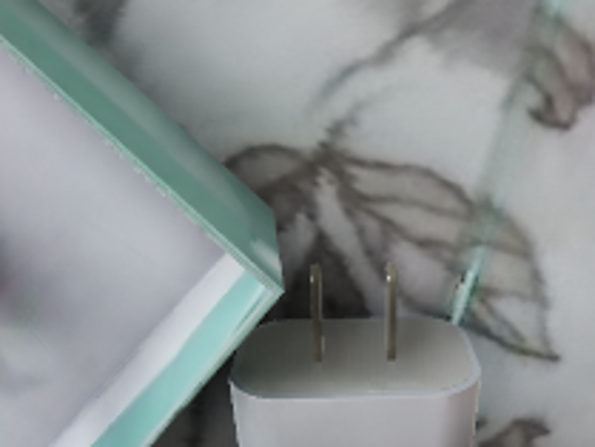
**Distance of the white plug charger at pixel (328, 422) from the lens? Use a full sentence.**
Judging by eye, the white plug charger at pixel (328, 422) is 9.2 cm from the camera.

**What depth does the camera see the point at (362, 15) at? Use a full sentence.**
Judging by eye, the point at (362, 15) is 10.2 cm from the camera.

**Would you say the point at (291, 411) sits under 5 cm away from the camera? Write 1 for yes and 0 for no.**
0

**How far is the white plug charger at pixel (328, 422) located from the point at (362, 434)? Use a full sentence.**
Between the white plug charger at pixel (328, 422) and the point at (362, 434), the distance is 0.6 cm.

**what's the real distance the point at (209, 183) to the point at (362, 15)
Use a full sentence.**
From the point at (209, 183) to the point at (362, 15) it is 4.0 cm.

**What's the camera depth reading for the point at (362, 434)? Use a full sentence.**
The range from the camera to the point at (362, 434) is 9.3 cm.

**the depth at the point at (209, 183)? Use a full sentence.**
The camera sees the point at (209, 183) at a depth of 9.5 cm.

